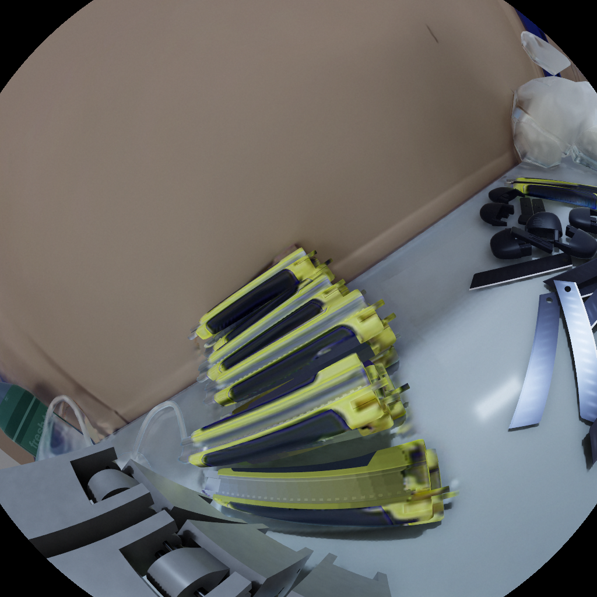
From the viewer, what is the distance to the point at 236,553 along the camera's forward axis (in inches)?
1.47

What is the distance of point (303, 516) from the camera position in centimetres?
8.4

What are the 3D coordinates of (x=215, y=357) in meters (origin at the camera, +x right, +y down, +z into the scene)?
(-0.070, 0.050, 0.198)

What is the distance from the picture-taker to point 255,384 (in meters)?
0.149

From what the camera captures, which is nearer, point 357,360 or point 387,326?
point 357,360

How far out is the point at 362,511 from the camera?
7.5cm

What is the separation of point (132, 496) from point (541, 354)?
0.623ft

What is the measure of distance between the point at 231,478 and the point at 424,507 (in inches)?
4.38

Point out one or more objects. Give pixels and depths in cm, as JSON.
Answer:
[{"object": "finished yellow knife", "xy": [526, 186], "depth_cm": 17.4}, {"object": "white plastic bag", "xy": [527, 132], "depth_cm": 17.0}, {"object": "loose blade", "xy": [508, 270], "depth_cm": 14.5}]

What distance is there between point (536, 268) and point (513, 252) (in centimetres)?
2.3

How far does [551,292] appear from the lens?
109mm

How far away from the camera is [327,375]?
12.2 cm

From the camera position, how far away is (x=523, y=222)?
15.9 cm

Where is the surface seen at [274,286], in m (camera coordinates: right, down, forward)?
(-0.019, -0.010, 0.200)

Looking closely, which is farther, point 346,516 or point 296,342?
point 296,342

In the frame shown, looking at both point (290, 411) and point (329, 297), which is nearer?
point (290, 411)

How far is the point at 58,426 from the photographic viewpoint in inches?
7.78

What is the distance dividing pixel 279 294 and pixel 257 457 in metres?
0.128
